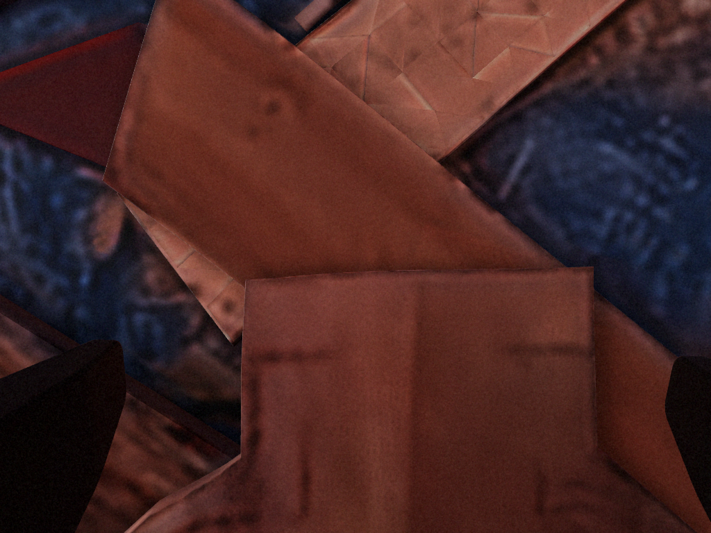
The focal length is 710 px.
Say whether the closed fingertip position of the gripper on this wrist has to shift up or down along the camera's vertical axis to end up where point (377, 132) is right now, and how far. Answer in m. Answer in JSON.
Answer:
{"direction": "up", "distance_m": 0.049}

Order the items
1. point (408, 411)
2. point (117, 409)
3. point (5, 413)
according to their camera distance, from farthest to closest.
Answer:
1. point (408, 411)
2. point (117, 409)
3. point (5, 413)

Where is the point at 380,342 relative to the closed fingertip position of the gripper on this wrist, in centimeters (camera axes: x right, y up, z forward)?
(-0.1, 0.2, 4.1)

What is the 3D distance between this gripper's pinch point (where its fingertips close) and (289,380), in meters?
0.047

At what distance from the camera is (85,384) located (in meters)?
0.096

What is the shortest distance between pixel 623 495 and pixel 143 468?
0.355 ft

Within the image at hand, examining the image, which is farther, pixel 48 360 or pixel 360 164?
pixel 360 164

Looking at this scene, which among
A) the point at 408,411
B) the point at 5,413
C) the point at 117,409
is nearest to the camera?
the point at 5,413

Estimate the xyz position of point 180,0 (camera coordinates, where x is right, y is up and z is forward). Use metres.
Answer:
(-0.040, 0.061, 0.164)

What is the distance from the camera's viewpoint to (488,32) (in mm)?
173

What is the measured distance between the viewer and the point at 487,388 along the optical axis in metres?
0.155

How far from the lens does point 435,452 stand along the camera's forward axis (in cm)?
15.4

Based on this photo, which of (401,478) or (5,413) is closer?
(5,413)

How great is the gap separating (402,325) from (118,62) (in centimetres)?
9.5

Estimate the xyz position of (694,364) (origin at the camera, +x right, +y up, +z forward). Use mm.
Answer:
(50, -14, 105)

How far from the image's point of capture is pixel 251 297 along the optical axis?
0.507 ft

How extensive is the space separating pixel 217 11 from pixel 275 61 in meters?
0.018

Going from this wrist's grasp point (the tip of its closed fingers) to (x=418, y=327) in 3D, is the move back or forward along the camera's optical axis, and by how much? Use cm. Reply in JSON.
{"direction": "forward", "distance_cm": 4.1}

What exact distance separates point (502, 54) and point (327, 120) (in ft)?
0.153

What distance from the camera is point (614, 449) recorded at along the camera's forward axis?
16.7 cm

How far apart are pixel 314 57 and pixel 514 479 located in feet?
0.355

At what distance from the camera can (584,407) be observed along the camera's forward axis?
15.7 centimetres

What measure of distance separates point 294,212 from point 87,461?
0.082 metres

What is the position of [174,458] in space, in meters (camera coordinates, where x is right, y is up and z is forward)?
(-0.042, -0.044, 0.165)

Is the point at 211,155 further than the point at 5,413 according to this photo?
Yes

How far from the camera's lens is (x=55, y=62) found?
175mm

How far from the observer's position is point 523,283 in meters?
0.156
